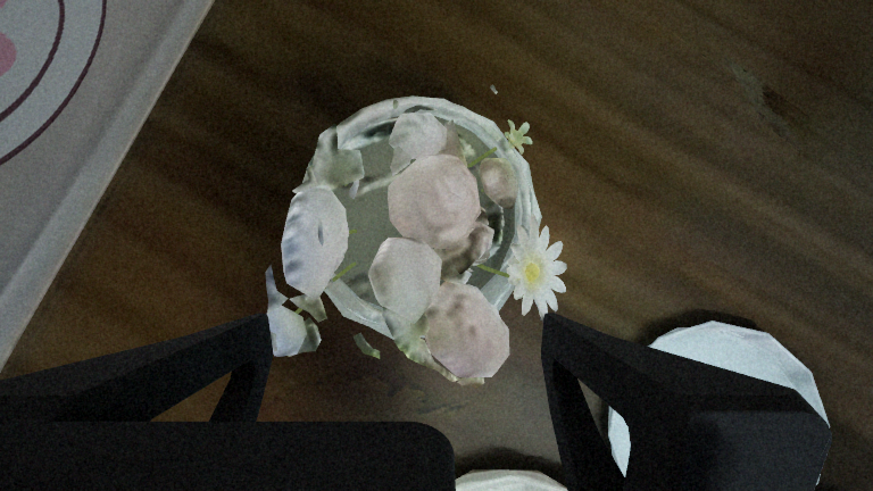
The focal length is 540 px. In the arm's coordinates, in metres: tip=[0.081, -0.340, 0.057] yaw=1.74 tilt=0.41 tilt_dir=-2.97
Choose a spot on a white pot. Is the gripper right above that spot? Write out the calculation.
White pot: pixel (457, 209)
Where the gripper would land: (410, 323)
Gap right in the image: about 0.014 m
Gap up in the image: about 0.036 m
Image right, in the arm's axes = (cos(yaw), sin(yaw)) = (cos(1.74), sin(1.74)) = (-0.168, 0.986)
Image up, in the arm's axes = (-sin(yaw), cos(yaw)) = (-0.986, -0.168)
Move = gap right * image right + gap up * image up = 0.014 * (-0.168, 0.986) + 0.036 * (-0.986, -0.168) = (-0.038, 0.008) m
Goal = tip + move = (0.081, -0.340) + (-0.038, 0.008) = (0.043, -0.332) m
Length of the move = sqrt((-0.038)^2 + 0.008^2) = 0.039 m
Lined up (within 0.02 m)? 0.039 >= 0.02, so no
